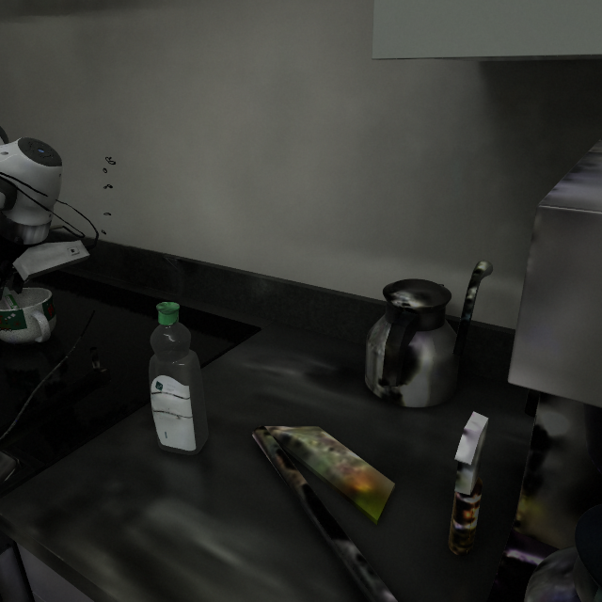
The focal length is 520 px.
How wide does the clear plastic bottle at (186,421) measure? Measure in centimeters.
7.3 centimetres.
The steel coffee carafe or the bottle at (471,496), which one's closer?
The bottle.
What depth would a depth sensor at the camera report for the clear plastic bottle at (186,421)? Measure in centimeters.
74.7 centimetres.
